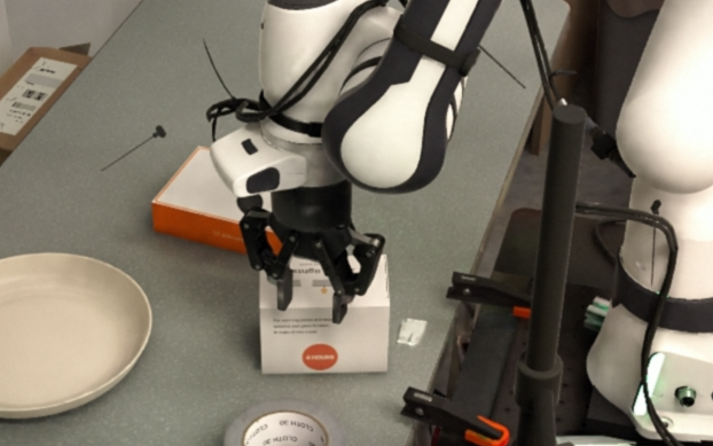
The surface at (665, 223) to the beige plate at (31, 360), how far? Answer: Approximately 0.69 meters
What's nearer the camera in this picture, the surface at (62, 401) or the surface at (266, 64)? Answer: The surface at (266, 64)
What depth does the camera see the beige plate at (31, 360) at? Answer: Approximately 1.53 meters
